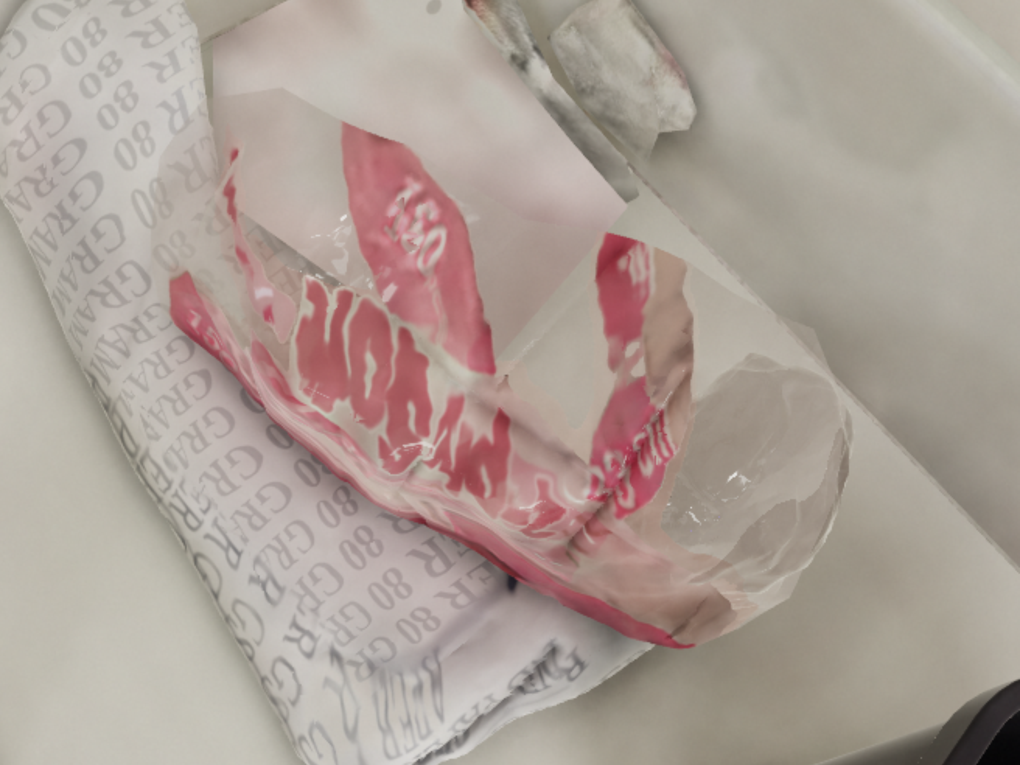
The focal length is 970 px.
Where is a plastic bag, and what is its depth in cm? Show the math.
Position in the image: (484, 296)
Edges: (157, 181), (825, 541)
Span in the image = √((825 − 157)² + (541 − 181)²) = 759 px
Actual span ≈ 25.6 cm
Distance = focal length × actual span ÷ span in the image = 970 × 25.6 ÷ 759 = 32.7 cm
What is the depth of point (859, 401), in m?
0.44
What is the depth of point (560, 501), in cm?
28.9
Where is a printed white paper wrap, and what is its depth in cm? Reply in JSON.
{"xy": [443, 652], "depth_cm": 34.1}
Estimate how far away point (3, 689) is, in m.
0.36
